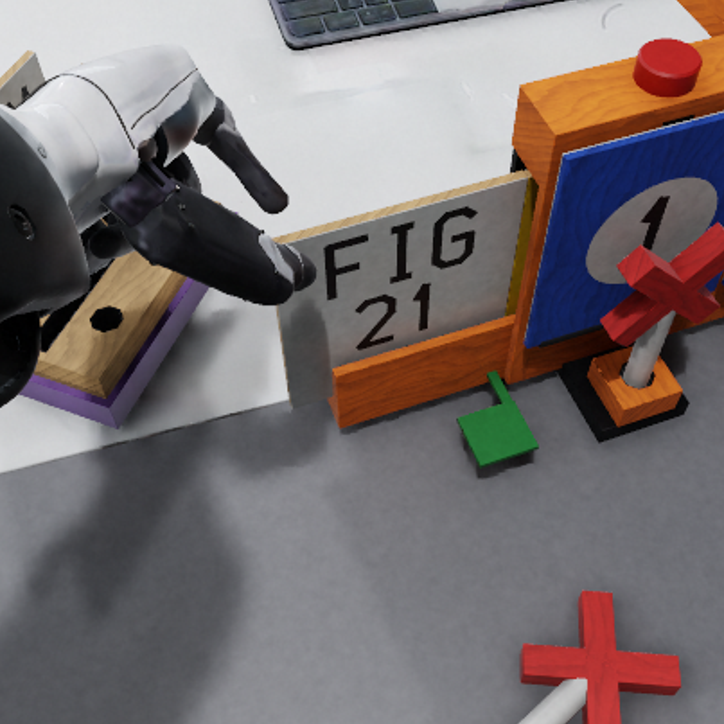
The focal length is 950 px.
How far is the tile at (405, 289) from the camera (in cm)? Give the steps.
Physical span ≈ 10.8 cm
Opposite edges: (278, 324), (513, 260)
Apparent span = sqrt((513 - 278)^2 + (324 - 260)^2) = 244 px
Distance from the camera = focal length * physical span / apparent span = 950 * 10.8 / 244 = 42.0 cm
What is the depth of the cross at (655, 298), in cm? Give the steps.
Physical span ≈ 6.5 cm
Opposite edges: (616, 341), (723, 226)
Apparent span = sqrt((723 - 616)^2 + (341 - 226)^2) = 157 px
Distance from the camera = focal length * physical span / apparent span = 950 * 6.5 / 157 = 39.3 cm
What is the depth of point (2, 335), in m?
0.173
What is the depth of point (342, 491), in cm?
45.2
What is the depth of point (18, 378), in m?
0.168
